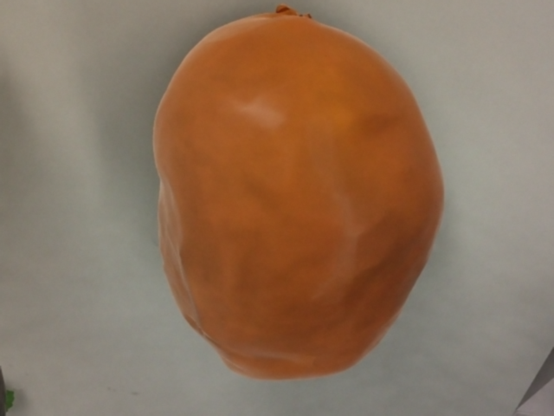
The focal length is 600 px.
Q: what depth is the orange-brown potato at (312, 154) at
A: I'd say 104 millimeters.
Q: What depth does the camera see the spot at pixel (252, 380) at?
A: Depth: 242 millimeters.
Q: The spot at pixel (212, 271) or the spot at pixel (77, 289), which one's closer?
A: Looks like the spot at pixel (212, 271).
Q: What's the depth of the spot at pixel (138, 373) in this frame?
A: Around 237 millimeters.
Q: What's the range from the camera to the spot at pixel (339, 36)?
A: 113 millimeters from the camera.
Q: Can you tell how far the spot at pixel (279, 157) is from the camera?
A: Depth: 104 millimeters.
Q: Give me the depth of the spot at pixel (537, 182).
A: The depth is 172 millimeters.
